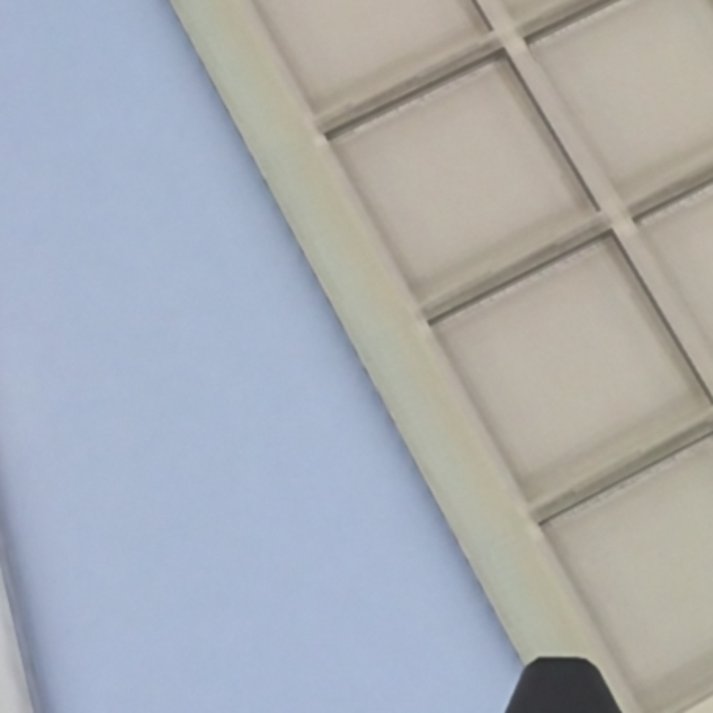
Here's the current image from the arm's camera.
Operator: How far does point column 390, row 57 lie from the point of view of this shot? Roughly is fine. Say it as you would aloud.
Robot: Twenty-two centimetres
Operator: How far does point column 364, row 369 lie from the point of view of this shot? Roughly is fine. Say it as you would aloud.
Robot: Twenty-one centimetres
Operator: How far does point column 431, row 226 lie from the point of view of this shot? Roughly is fine. Say it as you would aloud.
Robot: Twenty-two centimetres
